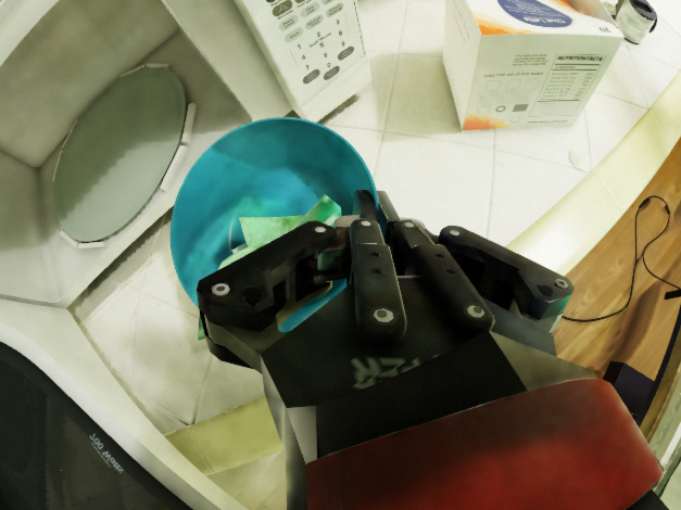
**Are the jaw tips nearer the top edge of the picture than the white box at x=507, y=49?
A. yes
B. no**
B

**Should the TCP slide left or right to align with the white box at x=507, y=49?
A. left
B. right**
B

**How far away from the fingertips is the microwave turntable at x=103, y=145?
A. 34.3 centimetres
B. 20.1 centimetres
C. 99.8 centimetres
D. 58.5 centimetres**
A

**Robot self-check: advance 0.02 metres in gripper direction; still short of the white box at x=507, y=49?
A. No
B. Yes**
B

